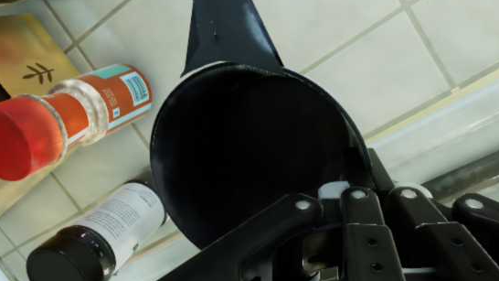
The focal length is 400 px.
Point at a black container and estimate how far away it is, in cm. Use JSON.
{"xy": [290, 131], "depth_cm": 20.0}
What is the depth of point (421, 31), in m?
0.244
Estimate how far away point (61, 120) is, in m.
0.227
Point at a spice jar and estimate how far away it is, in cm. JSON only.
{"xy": [108, 233], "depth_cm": 25.9}
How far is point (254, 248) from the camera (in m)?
0.101
